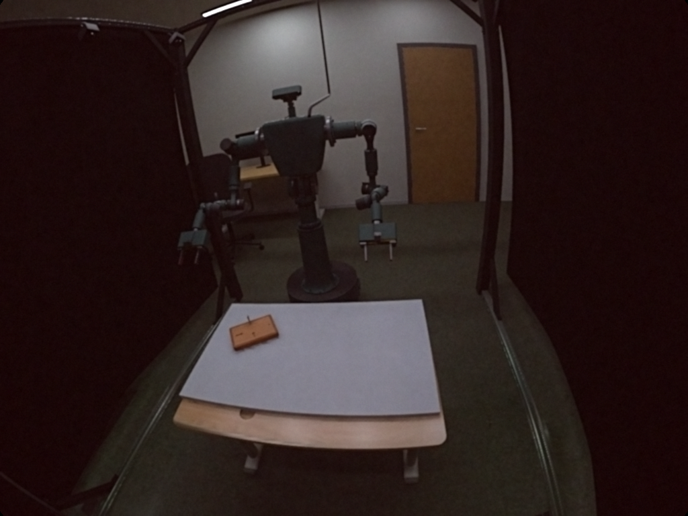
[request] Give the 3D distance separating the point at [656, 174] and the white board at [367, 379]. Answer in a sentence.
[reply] The 3D distance between the point at [656, 174] and the white board at [367, 379] comes to 1066mm.
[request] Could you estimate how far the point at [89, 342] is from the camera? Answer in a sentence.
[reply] The distance from the camera to the point at [89, 342] is 1083mm.
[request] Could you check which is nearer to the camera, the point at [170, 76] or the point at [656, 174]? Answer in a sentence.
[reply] The nearer to the camera, of the point at [170, 76] and the point at [656, 174], is the point at [656, 174].
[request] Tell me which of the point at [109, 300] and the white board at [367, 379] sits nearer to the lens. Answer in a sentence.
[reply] Between the point at [109, 300] and the white board at [367, 379], the one that comes first in depth is the white board at [367, 379].
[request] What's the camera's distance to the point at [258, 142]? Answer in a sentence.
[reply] The distance from the camera to the point at [258, 142] is 1406mm.
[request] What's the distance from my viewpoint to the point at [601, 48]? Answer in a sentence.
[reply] The distance between the lens and the point at [601, 48] is 535mm.
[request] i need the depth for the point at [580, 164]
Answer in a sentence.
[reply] The camera's distance to the point at [580, 164] comes out to 900mm.
